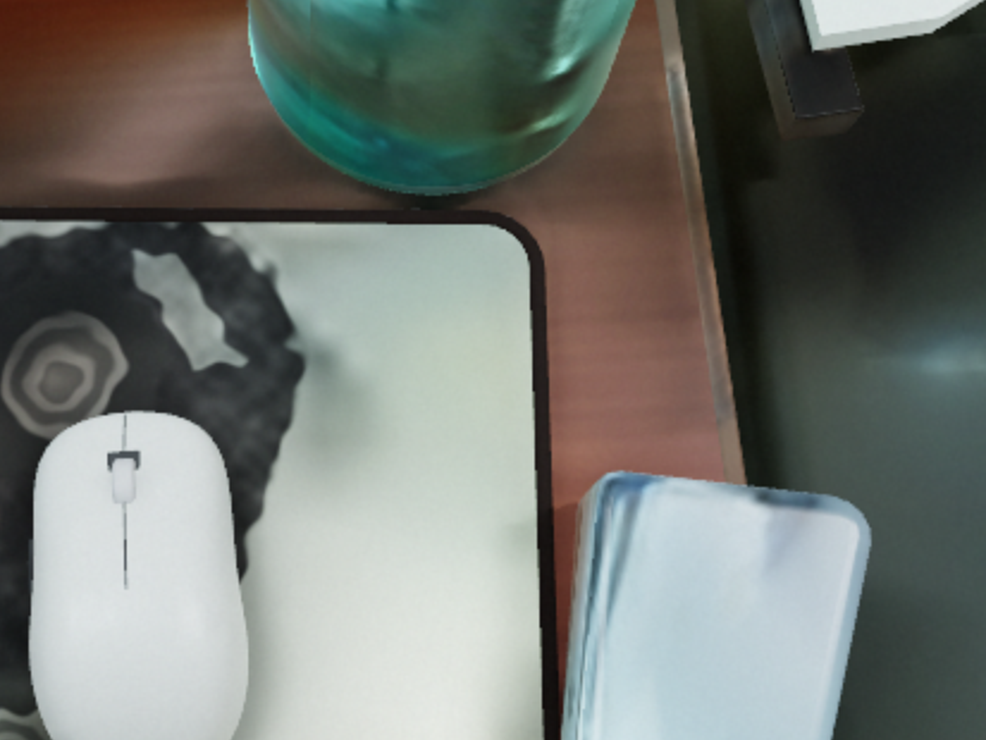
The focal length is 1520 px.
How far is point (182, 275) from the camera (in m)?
0.452
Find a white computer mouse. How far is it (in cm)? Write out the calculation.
Position in the image: (122, 583)
Edge pixels: (31, 601), (240, 601)
Apparent size = 240 − 31 = 209 px
True size ≈ 5.6 cm
Depth = focal length × true size ÷ apparent size = 1520 × 5.6 ÷ 209 = 40.7 cm
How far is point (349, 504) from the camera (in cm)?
43.3
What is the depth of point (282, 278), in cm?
45.1
